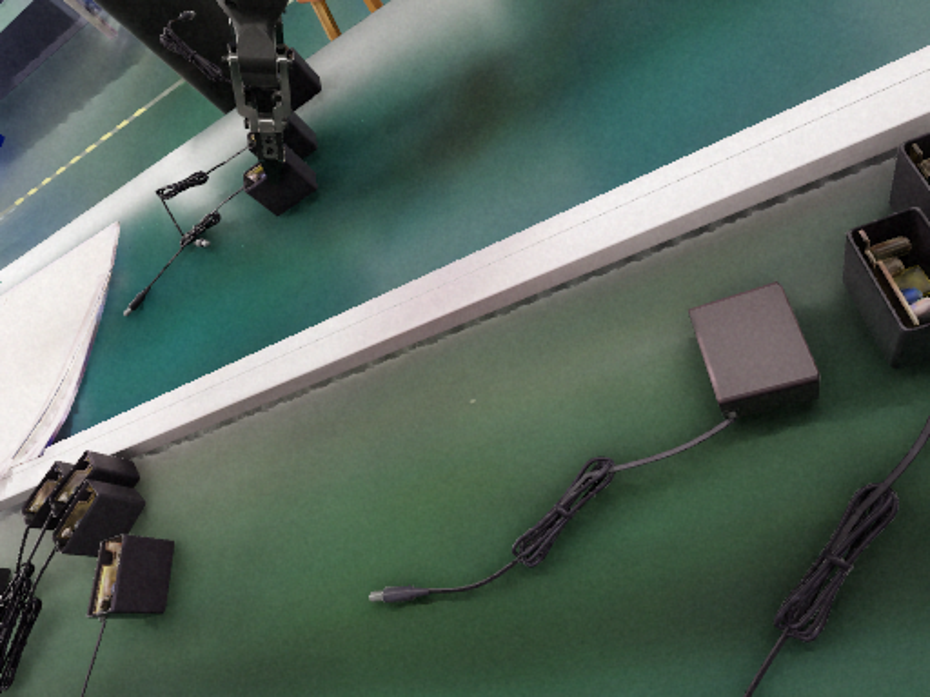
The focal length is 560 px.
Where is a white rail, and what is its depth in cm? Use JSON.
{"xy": [306, 358], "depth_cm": 39.9}
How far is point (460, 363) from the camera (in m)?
0.351
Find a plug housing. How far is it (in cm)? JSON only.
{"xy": [734, 354], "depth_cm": 24.5}
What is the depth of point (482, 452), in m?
0.319
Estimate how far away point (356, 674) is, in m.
0.304
